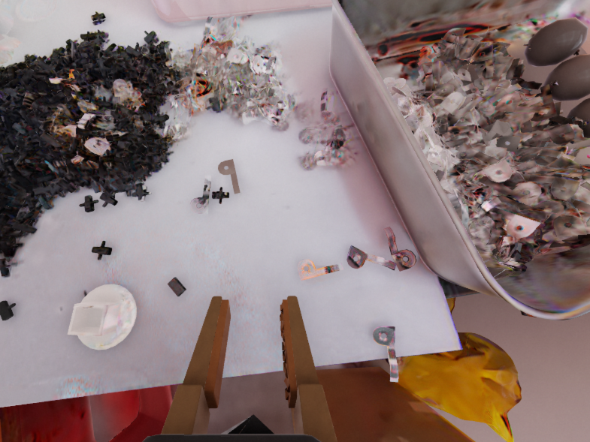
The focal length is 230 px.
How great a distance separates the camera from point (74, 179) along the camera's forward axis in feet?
0.384

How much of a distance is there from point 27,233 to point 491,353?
0.901 m

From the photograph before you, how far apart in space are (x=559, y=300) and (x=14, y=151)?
29.3 centimetres

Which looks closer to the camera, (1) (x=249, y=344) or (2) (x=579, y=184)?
(1) (x=249, y=344)

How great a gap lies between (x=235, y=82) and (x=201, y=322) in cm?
15.7

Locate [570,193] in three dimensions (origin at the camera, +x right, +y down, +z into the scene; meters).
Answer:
(0.138, -0.015, 0.142)

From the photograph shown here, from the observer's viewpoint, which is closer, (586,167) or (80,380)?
(80,380)

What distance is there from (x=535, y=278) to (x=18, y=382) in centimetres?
26.9

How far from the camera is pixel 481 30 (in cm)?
20.9

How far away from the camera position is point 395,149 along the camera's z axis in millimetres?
126

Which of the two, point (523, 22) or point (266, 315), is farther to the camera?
point (523, 22)

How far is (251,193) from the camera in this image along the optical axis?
0.462 feet

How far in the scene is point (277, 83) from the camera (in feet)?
0.523

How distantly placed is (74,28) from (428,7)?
0.270 m

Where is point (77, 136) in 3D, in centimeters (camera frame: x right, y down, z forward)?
(-14.1, -5.5, 12.3)

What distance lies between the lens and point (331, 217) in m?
0.145

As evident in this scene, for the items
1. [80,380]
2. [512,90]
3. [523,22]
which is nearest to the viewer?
[80,380]

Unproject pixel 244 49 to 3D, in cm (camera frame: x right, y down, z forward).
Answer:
(-3.9, -12.2, 15.3)

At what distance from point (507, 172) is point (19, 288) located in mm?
280

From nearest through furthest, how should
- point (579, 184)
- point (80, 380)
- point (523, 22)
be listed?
1. point (80, 380)
2. point (579, 184)
3. point (523, 22)

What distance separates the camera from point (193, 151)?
14.2cm

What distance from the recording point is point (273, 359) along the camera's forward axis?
0.121 m

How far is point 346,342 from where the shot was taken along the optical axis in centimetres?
12.9
